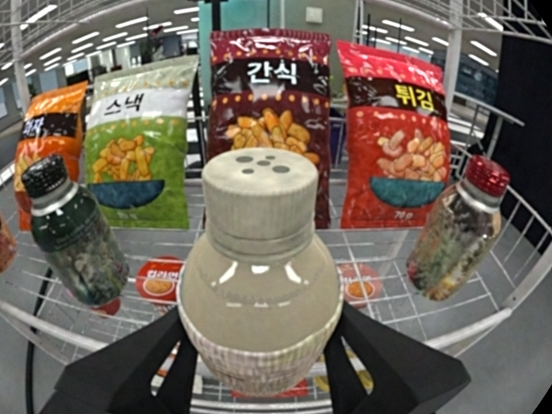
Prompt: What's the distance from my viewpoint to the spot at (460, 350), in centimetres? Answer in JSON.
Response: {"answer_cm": 20.5}

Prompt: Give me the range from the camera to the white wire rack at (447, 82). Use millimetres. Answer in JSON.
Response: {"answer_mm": 242}

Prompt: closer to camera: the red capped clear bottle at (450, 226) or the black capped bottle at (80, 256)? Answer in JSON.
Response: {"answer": "black capped bottle"}

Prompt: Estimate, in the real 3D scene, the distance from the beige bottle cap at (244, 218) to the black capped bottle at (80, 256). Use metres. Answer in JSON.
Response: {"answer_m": 0.153}

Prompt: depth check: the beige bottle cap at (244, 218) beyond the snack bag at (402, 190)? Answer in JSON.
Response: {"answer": false}

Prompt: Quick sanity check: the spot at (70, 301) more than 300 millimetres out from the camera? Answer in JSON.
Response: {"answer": true}

